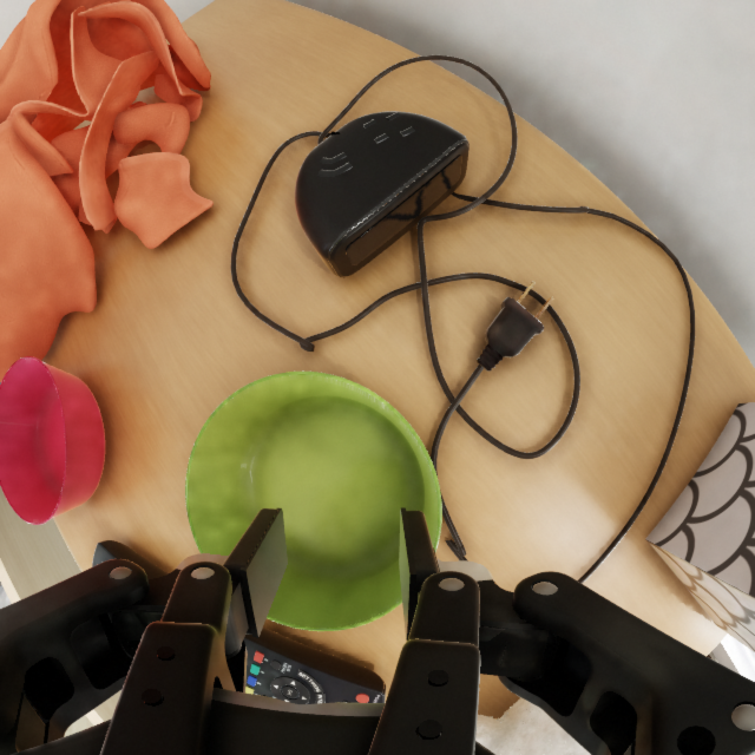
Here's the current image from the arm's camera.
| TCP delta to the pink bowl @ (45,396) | Left by 26 centimetres, then up by 2 centimetres, then forward by 12 centimetres. |
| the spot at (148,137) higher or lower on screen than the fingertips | Higher. |
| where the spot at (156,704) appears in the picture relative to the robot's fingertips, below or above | Below. |
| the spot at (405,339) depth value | 21 centimetres. |
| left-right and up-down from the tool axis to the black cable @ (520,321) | Right by 8 centimetres, then up by 7 centimetres. |
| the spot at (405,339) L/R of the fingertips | Right. |
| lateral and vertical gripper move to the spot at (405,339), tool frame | Right by 3 centimetres, then up by 6 centimetres. |
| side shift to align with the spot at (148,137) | Left by 18 centimetres. |
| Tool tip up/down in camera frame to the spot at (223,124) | Up. |
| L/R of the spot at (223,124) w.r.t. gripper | Left. |
